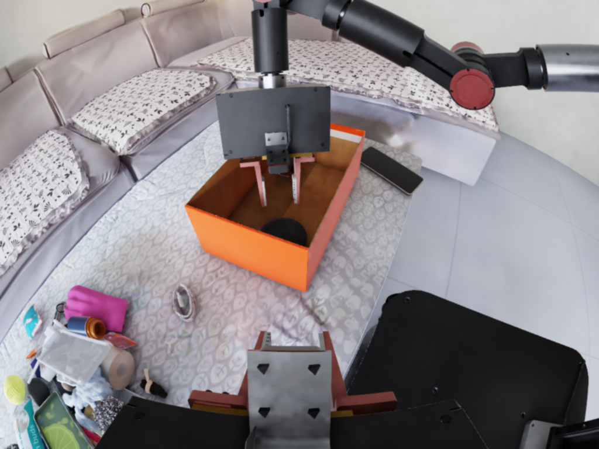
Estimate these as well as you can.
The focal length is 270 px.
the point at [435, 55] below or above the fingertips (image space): Above.
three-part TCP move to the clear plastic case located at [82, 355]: Left by 11.2 inches / down by 4.2 inches / forward by 2.4 inches.
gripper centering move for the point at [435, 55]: Right by 6.5 inches / up by 10.3 inches.
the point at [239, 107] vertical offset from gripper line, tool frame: Up by 7.6 inches.
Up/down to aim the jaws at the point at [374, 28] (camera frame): Up.
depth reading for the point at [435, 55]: 9.9 inches.
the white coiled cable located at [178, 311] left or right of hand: Left.
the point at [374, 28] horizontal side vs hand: Right.
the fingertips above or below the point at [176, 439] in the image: Above.
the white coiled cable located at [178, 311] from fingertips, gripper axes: Left by 6.8 inches / down by 3.1 inches / forward by 6.8 inches.
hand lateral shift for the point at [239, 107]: Left by 2.7 inches.
